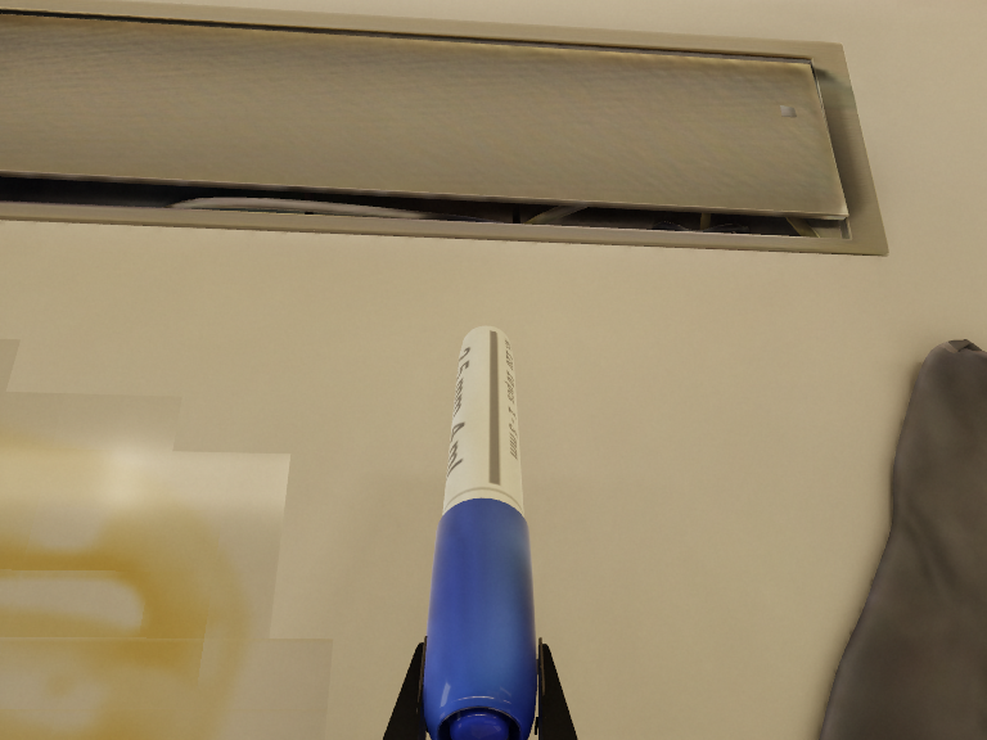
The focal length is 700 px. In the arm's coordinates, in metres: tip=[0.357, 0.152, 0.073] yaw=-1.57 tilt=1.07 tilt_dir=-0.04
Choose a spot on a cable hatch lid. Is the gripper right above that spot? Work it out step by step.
Cable hatch lid: pixel (517, 112)
Spot straight below the gripper: (478, 638)
Offset right in the picture ≈ 0.026 m
Offset up in the picture ≈ 0.260 m
Picture right, in the arm's axes = (cos(yaw), sin(yaw)) = (cos(-1.57), sin(-1.57)) = (0.001, -1.000)
Picture up, in the arm's axes = (-sin(yaw), cos(yaw)) = (1.000, 0.001)
Move = offset right × picture right + offset up × picture up = 0.026 × (0.001, -1.000) + 0.260 × (1.000, 0.001) = (0.260, -0.026) m
Target = tip + move = (0.357, 0.152) + (0.260, -0.026) = (0.617, 0.126) m
Distance to move = √(0.260² + (-0.026)²) = 0.261 m
Lined up (within 0.02 m)? 0.261 ≥ 0.02, so no
